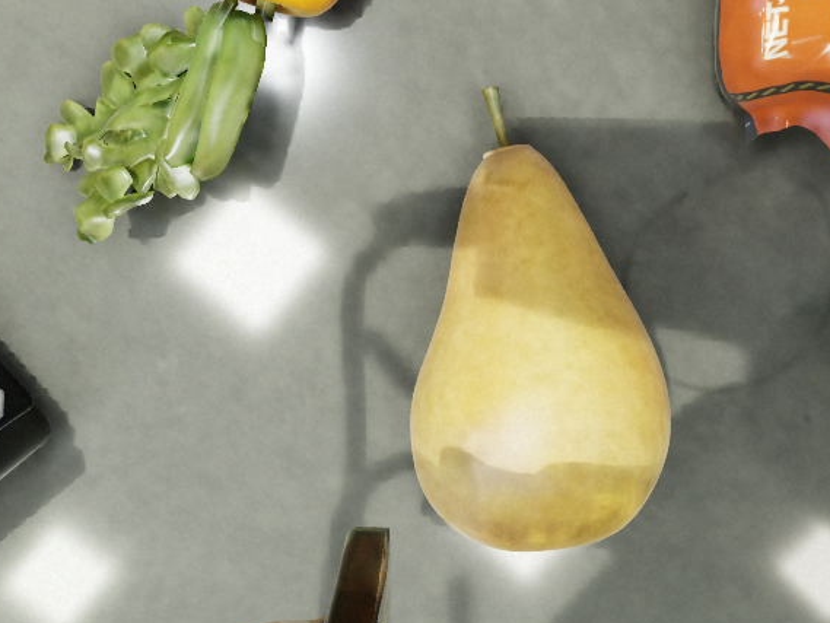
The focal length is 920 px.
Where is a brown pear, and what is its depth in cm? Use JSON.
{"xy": [544, 323], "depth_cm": 21.2}
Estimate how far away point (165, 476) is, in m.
0.28
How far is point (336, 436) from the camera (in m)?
0.28
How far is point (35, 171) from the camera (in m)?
0.26
